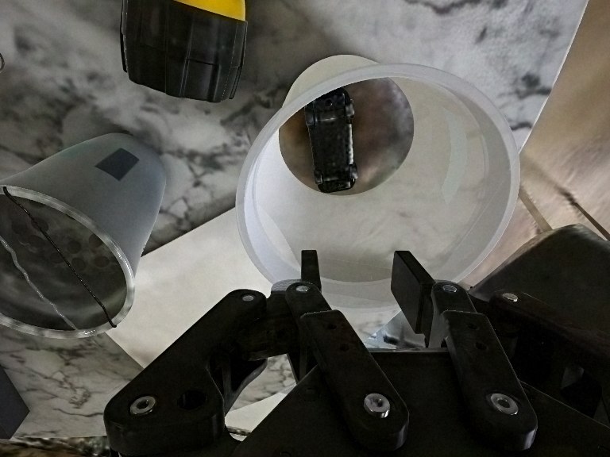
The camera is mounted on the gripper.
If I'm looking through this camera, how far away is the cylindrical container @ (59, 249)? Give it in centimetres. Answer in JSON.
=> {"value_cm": 17.4}
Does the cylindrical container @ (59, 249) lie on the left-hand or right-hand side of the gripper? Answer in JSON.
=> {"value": "left"}
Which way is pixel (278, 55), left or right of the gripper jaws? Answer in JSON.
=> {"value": "left"}
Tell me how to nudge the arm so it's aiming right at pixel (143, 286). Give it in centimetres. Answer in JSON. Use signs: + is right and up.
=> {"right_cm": -17.7, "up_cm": -9.2}
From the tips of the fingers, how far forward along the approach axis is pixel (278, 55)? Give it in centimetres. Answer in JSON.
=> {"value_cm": 10.8}
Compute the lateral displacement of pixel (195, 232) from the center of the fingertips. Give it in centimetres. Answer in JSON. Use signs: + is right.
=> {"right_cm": -11.4}
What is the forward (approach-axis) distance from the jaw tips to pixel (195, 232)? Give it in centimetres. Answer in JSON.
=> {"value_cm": 14.0}
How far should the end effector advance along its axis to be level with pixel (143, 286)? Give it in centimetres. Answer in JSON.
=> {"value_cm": 16.2}
